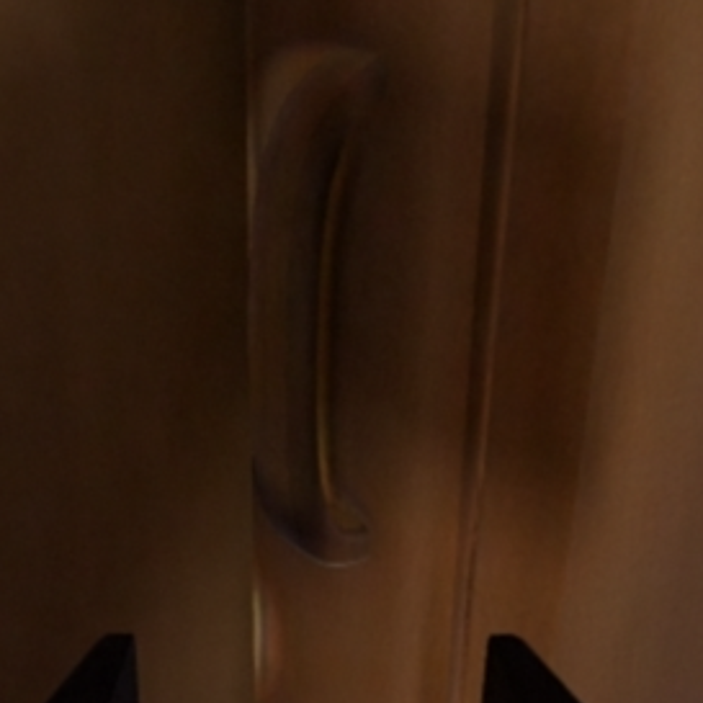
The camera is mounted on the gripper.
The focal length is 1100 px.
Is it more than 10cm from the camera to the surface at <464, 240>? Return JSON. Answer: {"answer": true}
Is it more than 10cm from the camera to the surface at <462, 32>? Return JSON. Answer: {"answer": true}
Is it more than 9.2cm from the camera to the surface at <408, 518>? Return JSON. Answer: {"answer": true}
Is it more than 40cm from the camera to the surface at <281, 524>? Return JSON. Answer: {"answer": false}
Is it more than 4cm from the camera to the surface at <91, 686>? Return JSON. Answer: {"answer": true}
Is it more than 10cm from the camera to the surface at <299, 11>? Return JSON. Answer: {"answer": true}
